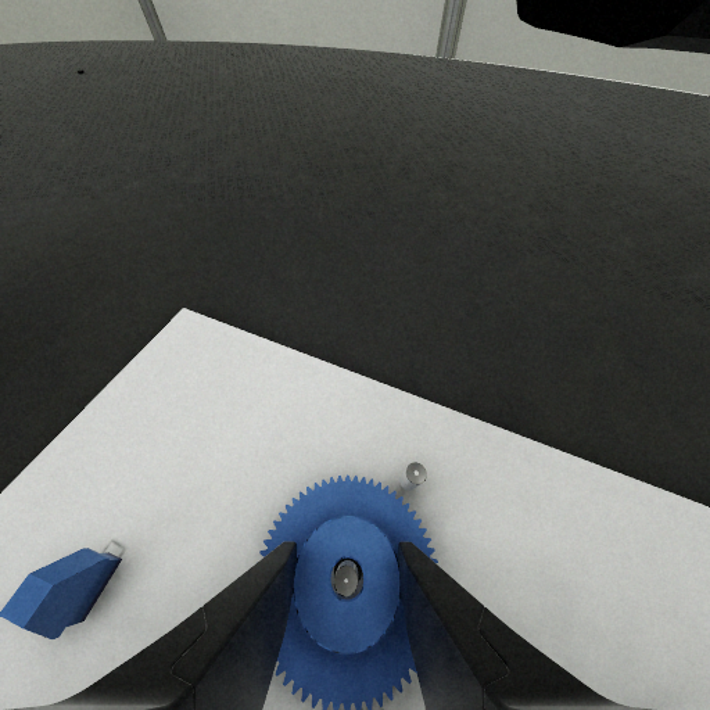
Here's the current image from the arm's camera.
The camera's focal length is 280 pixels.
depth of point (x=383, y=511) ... 10.5 centimetres
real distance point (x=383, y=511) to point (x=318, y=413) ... 5.1 centimetres
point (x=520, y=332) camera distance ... 16.8 centimetres
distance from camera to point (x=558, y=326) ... 17.0 centimetres
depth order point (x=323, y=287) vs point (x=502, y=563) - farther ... Point (x=323, y=287)
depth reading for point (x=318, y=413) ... 13.5 centimetres
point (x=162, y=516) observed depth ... 11.3 centimetres
